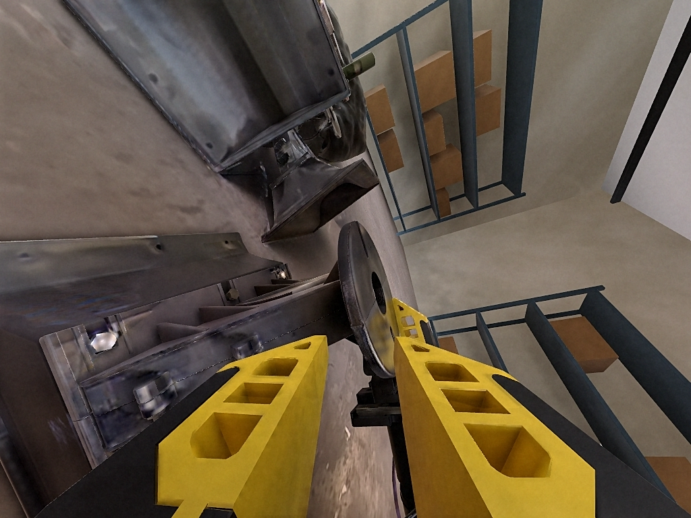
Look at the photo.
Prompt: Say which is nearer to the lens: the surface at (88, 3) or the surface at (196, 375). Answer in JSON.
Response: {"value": "surface at (196, 375)"}

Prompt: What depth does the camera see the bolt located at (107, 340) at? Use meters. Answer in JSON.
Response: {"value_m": 0.125}

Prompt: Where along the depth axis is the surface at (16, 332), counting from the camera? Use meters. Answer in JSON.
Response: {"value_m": 0.112}

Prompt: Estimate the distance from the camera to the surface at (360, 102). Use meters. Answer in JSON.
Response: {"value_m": 0.919}

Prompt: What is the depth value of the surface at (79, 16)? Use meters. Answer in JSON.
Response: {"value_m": 0.221}

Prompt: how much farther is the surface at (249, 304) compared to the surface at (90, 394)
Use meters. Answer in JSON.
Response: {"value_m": 0.076}

